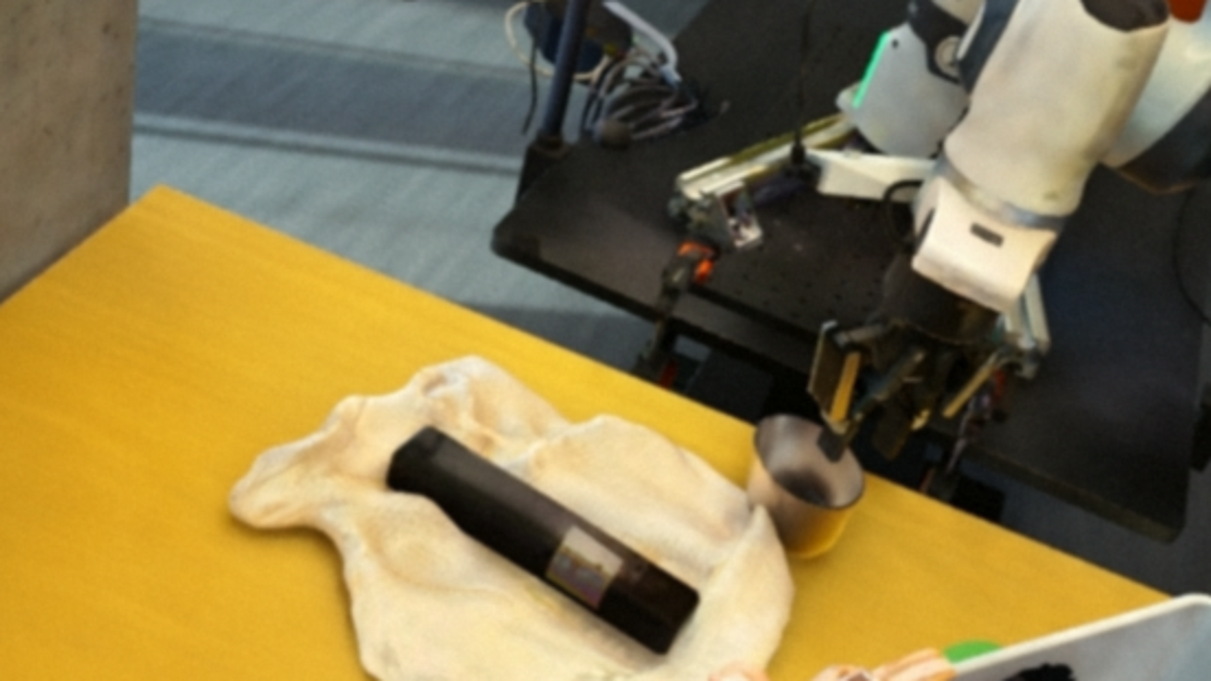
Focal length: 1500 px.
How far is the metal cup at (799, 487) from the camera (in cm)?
101.8
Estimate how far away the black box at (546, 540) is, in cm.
92.3
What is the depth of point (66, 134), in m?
1.016
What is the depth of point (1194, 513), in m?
2.475
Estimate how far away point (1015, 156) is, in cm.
86.1
